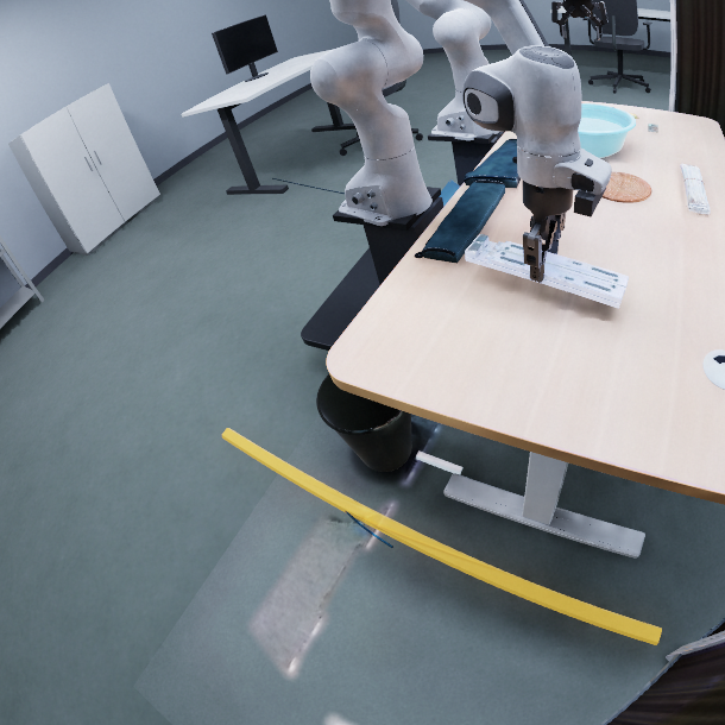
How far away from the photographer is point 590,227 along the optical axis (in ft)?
2.553

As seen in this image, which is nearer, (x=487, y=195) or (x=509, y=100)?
(x=509, y=100)

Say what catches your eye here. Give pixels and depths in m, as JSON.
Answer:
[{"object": "folded laptop stand", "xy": [611, 295], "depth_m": 0.584}, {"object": "brown woven round coaster", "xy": [624, 194], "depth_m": 0.818}]

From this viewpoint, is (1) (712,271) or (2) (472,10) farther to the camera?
(2) (472,10)

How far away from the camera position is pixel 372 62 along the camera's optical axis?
0.691 m

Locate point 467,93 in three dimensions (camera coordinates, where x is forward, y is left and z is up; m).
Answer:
(0.516, -0.141, 0.361)

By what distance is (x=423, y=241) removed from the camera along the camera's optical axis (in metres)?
0.871

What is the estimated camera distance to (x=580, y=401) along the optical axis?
54.1 centimetres

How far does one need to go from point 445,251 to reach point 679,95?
130.8 cm

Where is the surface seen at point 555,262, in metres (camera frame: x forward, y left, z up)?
(0.657, -0.309, 0.157)

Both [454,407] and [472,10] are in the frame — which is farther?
[472,10]

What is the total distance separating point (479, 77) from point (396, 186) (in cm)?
40.5

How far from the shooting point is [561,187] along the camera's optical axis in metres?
0.510

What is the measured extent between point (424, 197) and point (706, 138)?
94.9cm

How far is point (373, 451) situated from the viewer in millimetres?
1175

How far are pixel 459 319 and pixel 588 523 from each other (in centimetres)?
72.3

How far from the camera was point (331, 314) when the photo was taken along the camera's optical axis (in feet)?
5.236

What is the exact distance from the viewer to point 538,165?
502 mm
